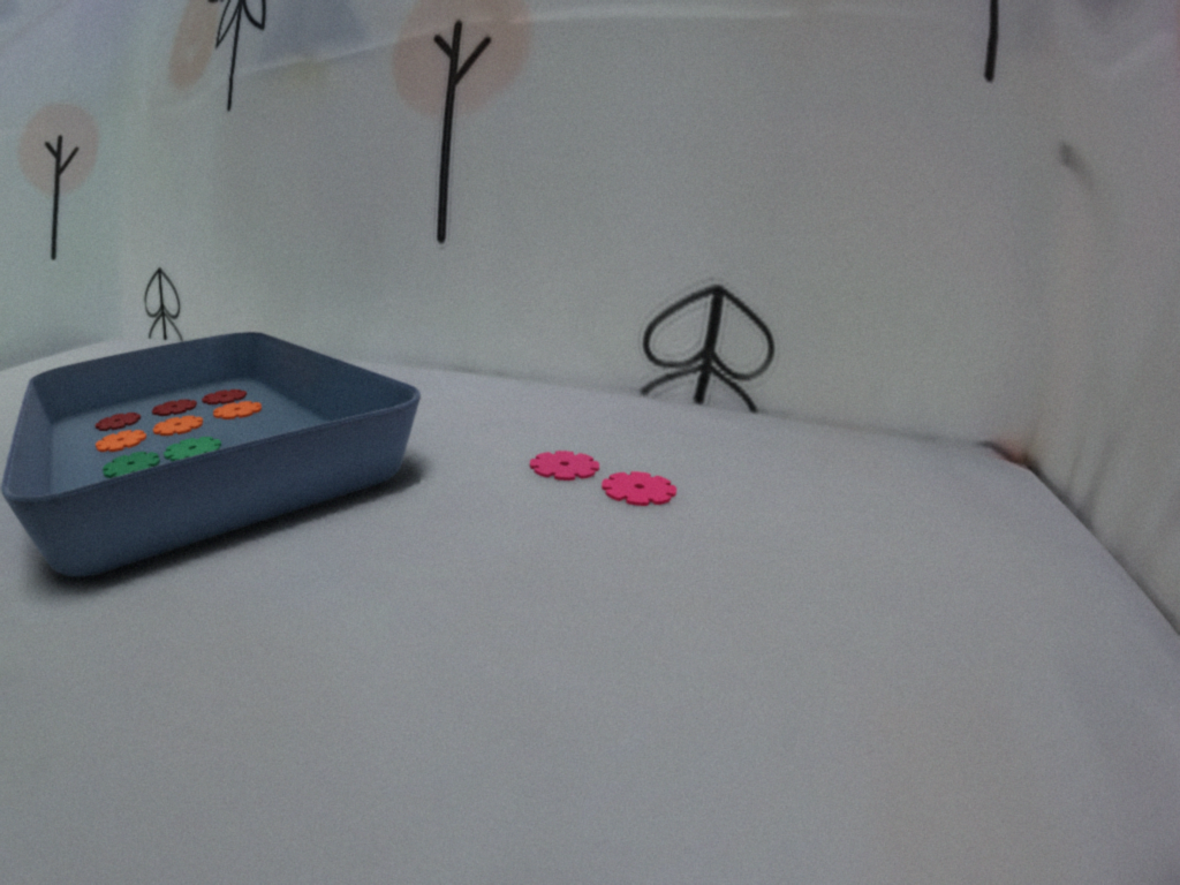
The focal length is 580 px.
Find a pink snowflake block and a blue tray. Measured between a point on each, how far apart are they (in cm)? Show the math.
Pink snowflake block: pixel (660, 492), depth ~ 25.5 cm
Blue tray: pixel (150, 511), depth ~ 16.1 cm
Difference in the image plane ~ 18.3 cm
Depth difference = 25.5 - 16.1 = 9.4 cm
Straight-line distance = sqrt(difference in the image plane**2 + depth difference**2) = sqrt(18.3**2 + 9.4**2) = 20.6 cm
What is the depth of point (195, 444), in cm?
26.5
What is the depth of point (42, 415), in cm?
25.5
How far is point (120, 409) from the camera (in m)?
0.317
